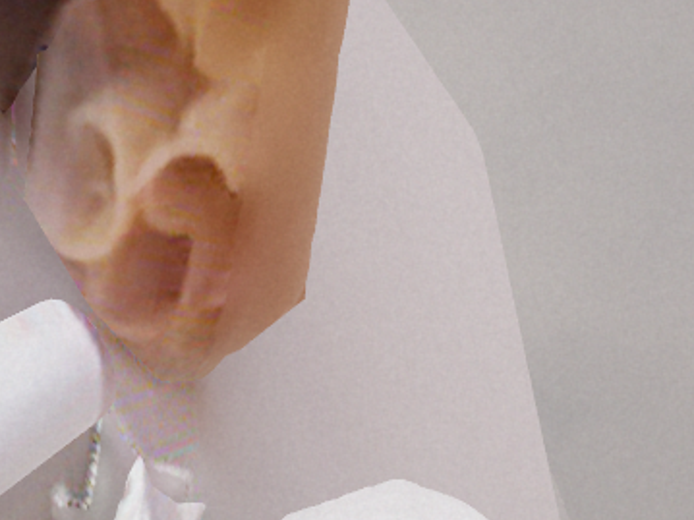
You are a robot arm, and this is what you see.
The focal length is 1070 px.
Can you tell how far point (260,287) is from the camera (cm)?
45.8
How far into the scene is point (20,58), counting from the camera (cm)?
34.9
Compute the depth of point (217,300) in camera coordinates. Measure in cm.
42.6
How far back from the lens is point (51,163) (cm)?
35.1
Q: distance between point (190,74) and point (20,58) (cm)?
6.5
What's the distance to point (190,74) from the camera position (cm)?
39.2
